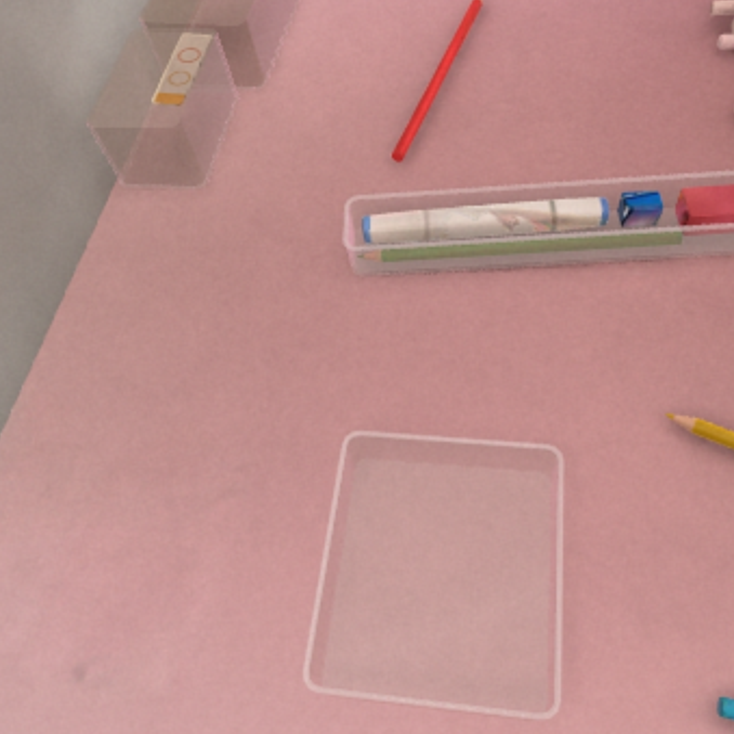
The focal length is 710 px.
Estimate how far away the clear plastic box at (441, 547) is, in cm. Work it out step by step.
Actual span: about 10.9 cm
Edges: (429, 709), (450, 437)
Span in pixels = sqrt((450 - 429)^2 + (709 - 437)^2) = 273 px
Distance = focal length * actual span / span in pixels = 710 * 10.9 / 273 = 28.3 cm
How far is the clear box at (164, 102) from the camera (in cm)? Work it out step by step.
Actual span: about 10.3 cm
Edges: (134, 187), (192, 28)
Span in pixels = sqrt((192 - 134)^2 + (187 - 28)^2) = 169 px
Distance = focal length * actual span / span in pixels = 710 * 10.3 / 169 = 43.3 cm
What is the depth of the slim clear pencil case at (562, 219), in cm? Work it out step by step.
Actual span: about 4.4 cm
Edges: (560, 181), (565, 264)
Span in pixels = sqrt((565 - 560)^2 + (264 - 181)^2) = 83 px
Distance = focal length * actual span / span in pixels = 710 * 4.4 / 83 = 37.6 cm
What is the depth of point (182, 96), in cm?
40.1
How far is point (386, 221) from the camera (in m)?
0.38
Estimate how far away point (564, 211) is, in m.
0.37
